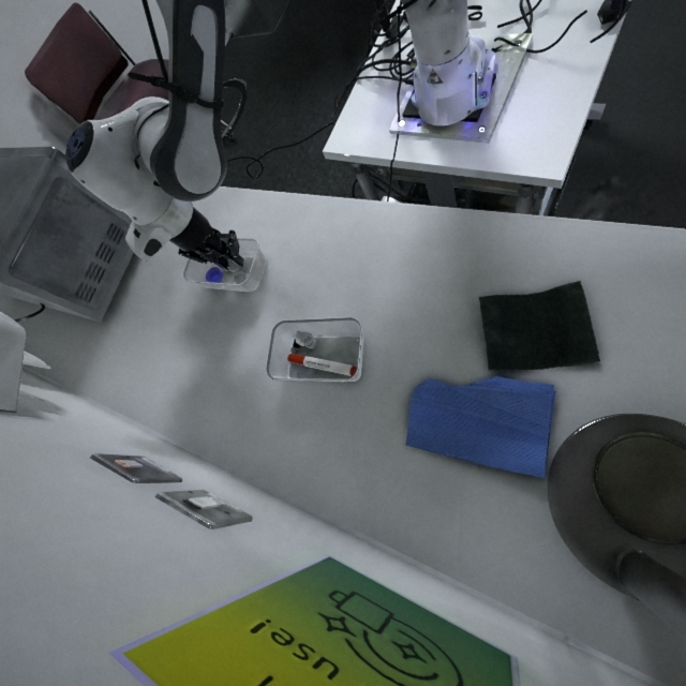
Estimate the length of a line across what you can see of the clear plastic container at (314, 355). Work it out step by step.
Actual size ≈ 11.3 cm
Edges: (314, 381), (315, 318)
Size in the image = √((315 − 314)² + (381 − 318)²) = 63 px
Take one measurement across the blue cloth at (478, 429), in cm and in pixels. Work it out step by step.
Actual size ≈ 12.4 cm
Edges: (474, 462), (486, 378)
Size in the image = √((486 − 474)² + (462 − 378)²) = 85 px
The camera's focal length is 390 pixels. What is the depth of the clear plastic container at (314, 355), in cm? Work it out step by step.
Depth = focal length × actual size / size in the image = 390 × 11.3 / 63 = 70.0 cm
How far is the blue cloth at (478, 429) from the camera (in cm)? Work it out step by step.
Depth = focal length × actual size / size in the image = 390 × 12.4 / 85 = 56.9 cm
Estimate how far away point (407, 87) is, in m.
1.031
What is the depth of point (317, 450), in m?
0.655
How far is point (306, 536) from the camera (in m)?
0.501
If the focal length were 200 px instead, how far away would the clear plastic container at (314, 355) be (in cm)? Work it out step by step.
Depth = focal length × actual size / size in the image = 200 × 11.3 / 63 = 35.9 cm
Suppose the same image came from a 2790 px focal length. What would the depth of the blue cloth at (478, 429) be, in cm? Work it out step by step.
Depth = focal length × actual size / size in the image = 2790 × 12.4 / 85 = 407.0 cm
